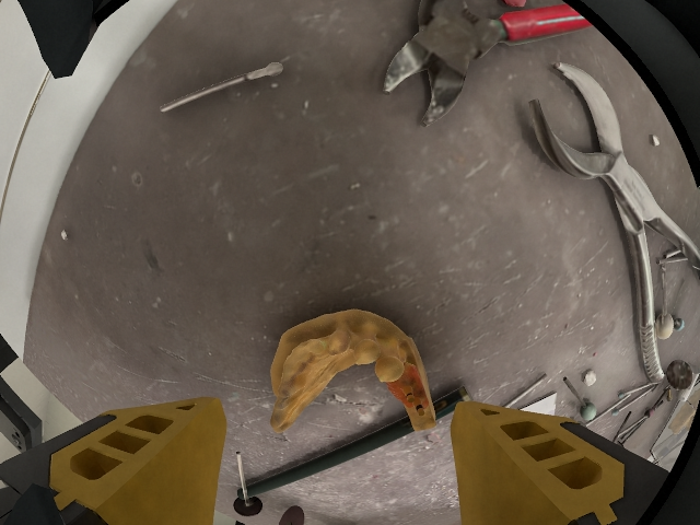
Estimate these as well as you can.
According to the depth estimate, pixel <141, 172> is 0.085 m from the camera.
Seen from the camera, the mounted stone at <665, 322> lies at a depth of 0.101 m.
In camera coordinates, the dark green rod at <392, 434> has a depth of 0.112 m.
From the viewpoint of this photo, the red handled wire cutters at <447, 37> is 0.068 m away.
